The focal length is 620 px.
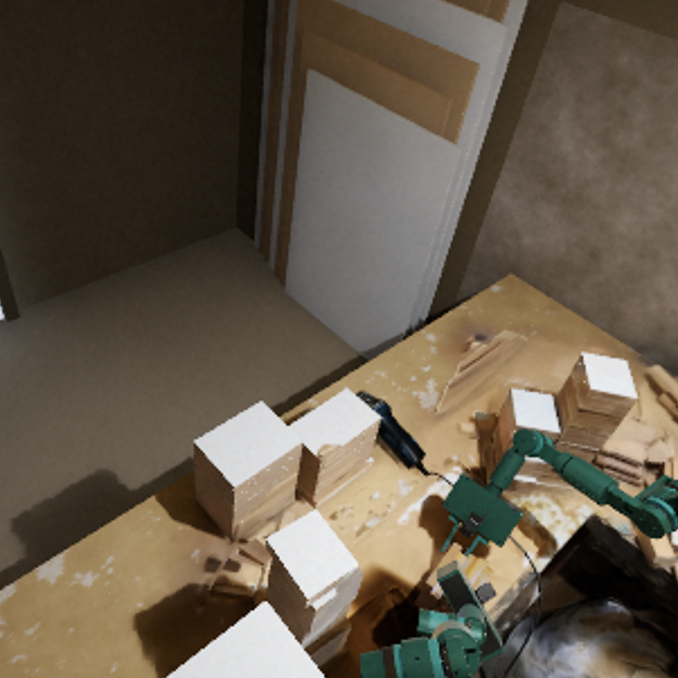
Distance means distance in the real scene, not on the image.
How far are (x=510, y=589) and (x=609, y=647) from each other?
0.510 metres

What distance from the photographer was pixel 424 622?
97.2cm

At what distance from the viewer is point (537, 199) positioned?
2165 mm

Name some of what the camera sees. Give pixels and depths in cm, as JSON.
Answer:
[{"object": "rectangular block", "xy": [325, 559], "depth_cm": 102.7}]

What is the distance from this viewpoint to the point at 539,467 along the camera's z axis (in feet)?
5.200

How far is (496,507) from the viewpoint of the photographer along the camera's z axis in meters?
1.352

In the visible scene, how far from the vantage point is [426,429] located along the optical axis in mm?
1766

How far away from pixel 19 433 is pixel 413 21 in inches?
84.21

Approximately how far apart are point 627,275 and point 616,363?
2.277ft

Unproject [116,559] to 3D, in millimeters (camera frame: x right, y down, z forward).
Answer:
(-499, 488, 1365)

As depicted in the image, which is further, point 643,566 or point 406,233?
point 406,233

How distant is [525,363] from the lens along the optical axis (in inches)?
79.56

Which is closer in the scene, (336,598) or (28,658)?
(336,598)

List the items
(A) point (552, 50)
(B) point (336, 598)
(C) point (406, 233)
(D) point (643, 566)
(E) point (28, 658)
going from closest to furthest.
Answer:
1. (B) point (336, 598)
2. (E) point (28, 658)
3. (D) point (643, 566)
4. (A) point (552, 50)
5. (C) point (406, 233)

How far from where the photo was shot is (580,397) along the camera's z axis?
4.771 ft

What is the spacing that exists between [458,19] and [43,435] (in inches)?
84.75

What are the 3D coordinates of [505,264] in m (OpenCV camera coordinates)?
(0.623, -0.286, 2.374)

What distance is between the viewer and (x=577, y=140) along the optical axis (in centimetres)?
197.9
